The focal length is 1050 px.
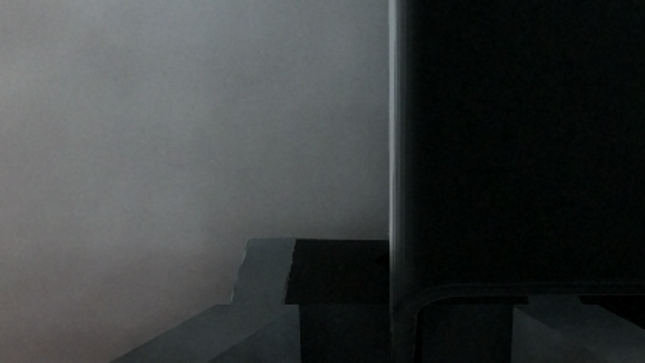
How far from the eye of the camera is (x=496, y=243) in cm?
8.5

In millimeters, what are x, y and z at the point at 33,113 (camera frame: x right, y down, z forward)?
(-40, -9, 146)

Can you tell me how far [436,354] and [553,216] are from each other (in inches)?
0.71

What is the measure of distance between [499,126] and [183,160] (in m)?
0.060

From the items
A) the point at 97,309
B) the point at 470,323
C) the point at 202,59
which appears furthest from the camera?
the point at 202,59

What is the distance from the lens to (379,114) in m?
0.143

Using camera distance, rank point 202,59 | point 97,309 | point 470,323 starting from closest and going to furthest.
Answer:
point 470,323, point 97,309, point 202,59

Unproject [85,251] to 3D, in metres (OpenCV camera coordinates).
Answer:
(-0.030, 0.009, 0.133)

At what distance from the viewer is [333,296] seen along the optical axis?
0.312 ft

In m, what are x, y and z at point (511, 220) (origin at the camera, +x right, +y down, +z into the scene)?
(0.016, 0.003, 0.086)

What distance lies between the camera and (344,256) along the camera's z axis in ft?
0.337

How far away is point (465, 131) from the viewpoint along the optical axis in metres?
0.092

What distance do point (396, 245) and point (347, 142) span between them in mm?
52

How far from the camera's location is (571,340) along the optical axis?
85 mm

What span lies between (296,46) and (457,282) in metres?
0.074

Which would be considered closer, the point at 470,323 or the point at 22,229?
the point at 470,323

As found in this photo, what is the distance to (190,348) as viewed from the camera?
86mm

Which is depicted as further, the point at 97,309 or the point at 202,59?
the point at 202,59

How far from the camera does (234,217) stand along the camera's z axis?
13.5 centimetres

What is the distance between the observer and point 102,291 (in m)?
0.130

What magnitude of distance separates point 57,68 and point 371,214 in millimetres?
51

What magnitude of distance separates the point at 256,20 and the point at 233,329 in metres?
0.075
